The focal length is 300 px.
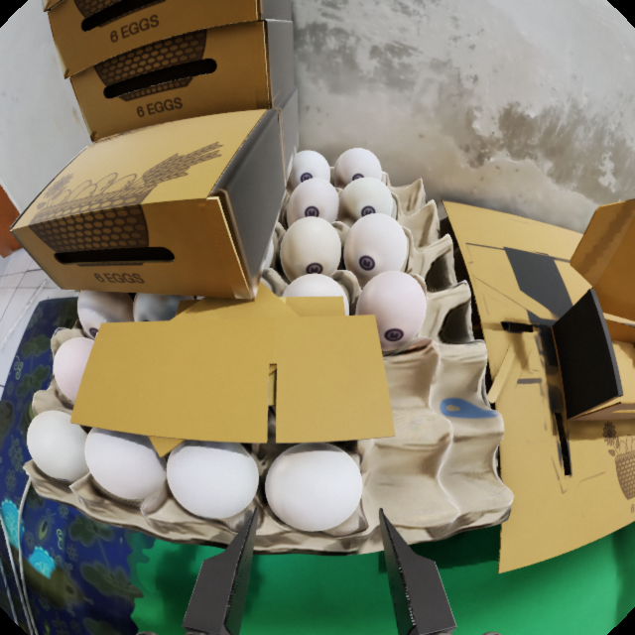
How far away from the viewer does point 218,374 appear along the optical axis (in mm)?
116

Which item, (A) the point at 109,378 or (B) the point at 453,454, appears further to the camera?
(B) the point at 453,454

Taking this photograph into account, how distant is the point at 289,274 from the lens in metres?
0.195

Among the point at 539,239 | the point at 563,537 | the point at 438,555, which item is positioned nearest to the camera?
the point at 563,537

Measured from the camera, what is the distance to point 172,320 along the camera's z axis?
132 mm

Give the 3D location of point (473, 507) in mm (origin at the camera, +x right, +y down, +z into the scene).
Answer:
(88, 107, 127)

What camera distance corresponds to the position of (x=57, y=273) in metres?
0.135

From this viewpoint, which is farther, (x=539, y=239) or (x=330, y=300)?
(x=539, y=239)

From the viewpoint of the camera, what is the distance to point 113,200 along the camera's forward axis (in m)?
0.095

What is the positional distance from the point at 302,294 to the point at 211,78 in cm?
14.5

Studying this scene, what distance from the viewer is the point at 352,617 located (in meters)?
0.204

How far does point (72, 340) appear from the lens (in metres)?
0.137

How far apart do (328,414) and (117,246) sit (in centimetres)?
11.9

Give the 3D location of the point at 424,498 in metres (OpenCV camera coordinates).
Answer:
(0.055, 0.094, 0.127)

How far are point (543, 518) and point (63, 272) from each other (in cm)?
36.2

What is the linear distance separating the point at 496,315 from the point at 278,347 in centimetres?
19.7

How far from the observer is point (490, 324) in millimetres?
217

